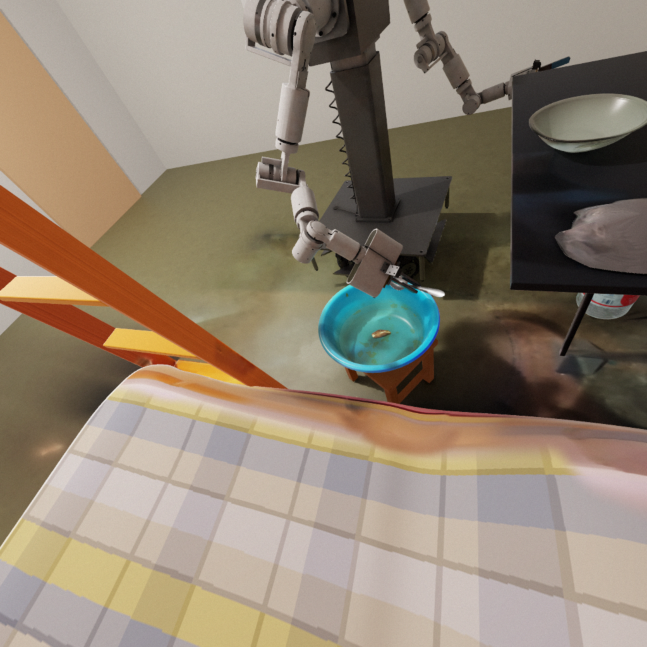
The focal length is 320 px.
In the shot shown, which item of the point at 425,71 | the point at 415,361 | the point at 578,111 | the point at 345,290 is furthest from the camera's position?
the point at 425,71

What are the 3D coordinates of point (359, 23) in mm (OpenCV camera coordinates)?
(103, -847, 896)

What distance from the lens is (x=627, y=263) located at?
0.481m

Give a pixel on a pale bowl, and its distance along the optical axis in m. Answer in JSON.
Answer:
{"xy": [620, 114], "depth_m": 0.677}

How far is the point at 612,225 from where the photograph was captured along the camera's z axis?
1.668ft

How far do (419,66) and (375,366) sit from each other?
4.077 ft

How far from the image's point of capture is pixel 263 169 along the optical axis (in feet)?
3.002

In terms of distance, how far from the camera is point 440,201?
1.436m

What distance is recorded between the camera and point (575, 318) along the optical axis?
3.266 feet

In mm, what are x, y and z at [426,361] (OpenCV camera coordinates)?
(363, 134, 1114)

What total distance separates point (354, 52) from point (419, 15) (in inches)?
19.84

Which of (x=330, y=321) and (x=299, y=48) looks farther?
(x=330, y=321)

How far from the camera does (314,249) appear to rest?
82.2 centimetres

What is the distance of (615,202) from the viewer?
0.559m

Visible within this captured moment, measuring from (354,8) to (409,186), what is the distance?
0.816m

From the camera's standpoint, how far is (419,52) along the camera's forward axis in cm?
123.3

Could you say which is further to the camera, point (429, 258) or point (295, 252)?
point (429, 258)

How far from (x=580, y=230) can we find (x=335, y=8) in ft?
2.744
